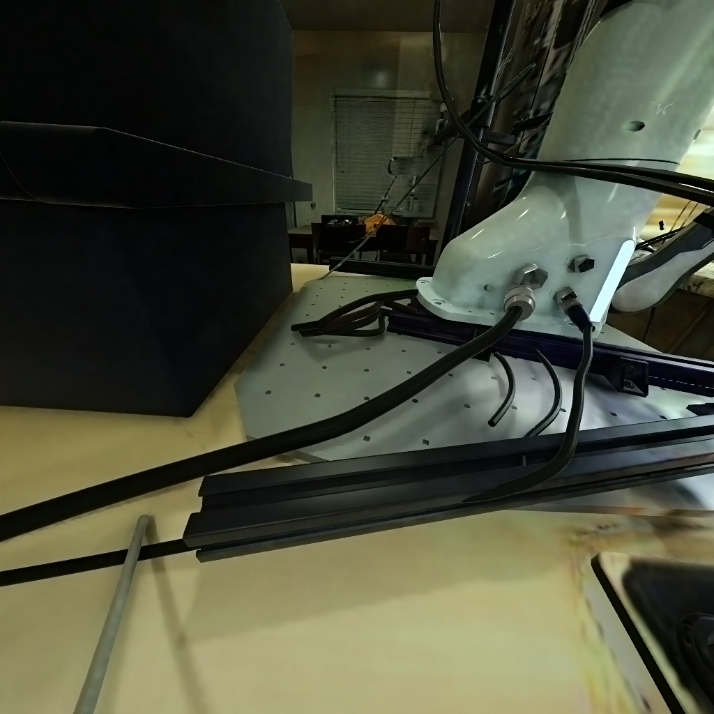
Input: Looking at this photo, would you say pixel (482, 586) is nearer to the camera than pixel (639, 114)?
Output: Yes.
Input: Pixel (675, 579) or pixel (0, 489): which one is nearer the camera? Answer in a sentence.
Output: In the comparison between pixel (675, 579) and pixel (0, 489), the closer to the camera is pixel (675, 579).
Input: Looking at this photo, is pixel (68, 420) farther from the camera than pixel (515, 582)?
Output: Yes.
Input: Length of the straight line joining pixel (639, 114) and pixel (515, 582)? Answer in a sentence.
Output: Between pixel (639, 114) and pixel (515, 582), the distance is 12.9 inches.
